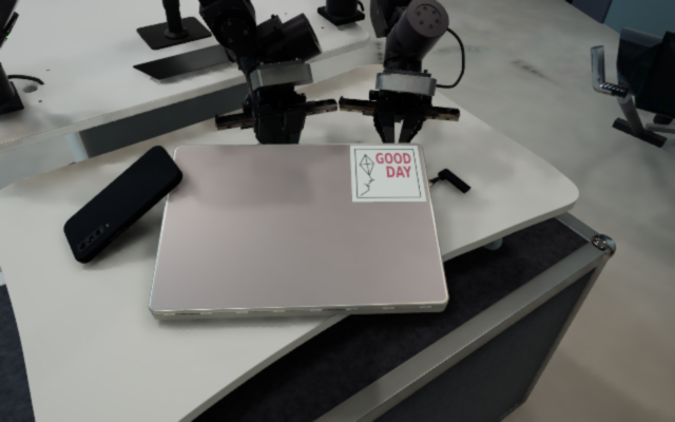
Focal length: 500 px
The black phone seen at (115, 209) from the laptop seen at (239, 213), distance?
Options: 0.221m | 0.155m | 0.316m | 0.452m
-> 0.155m
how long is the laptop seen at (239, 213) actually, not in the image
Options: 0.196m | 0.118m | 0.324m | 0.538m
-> 0.324m
